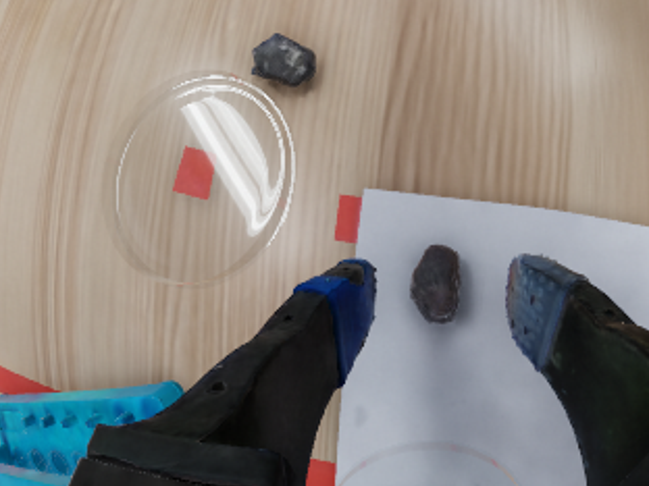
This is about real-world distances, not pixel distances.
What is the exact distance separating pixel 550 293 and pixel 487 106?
10.2 centimetres

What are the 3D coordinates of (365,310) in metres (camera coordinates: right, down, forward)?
(0.011, 0.018, 0.105)

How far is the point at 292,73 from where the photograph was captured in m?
0.162

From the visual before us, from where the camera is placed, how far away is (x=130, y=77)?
0.193 metres

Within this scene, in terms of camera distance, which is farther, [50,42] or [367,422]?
[50,42]

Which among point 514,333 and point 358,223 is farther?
point 358,223

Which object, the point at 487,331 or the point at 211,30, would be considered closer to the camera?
the point at 487,331

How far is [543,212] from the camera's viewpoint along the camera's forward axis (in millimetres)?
145

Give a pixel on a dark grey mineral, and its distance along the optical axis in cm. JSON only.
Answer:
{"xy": [273, 55], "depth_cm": 15.9}

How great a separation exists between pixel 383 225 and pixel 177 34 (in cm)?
15.0

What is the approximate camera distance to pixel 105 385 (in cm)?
18.7

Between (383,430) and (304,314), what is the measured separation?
9.8 cm

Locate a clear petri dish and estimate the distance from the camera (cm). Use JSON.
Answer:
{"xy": [204, 146], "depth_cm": 17.6}

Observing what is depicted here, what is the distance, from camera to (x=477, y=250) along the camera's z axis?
150mm

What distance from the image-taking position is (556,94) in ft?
0.487

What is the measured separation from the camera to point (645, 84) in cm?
13.9

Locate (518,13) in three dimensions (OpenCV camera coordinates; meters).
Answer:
(0.085, -0.111, 0.153)

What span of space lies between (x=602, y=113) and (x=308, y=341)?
160 millimetres

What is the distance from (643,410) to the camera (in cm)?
5.0
